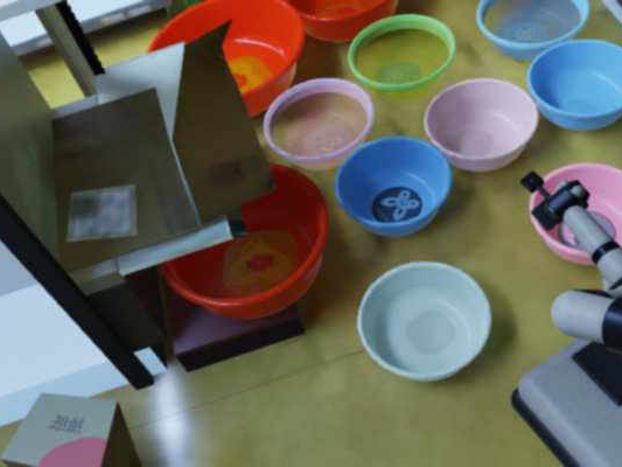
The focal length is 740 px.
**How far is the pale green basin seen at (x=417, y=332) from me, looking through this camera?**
Approximately 6.7 ft.

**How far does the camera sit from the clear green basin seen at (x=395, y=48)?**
It's roughly 9.0 ft from the lens.

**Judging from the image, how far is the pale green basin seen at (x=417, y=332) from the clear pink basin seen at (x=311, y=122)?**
About 3.0 ft apart.

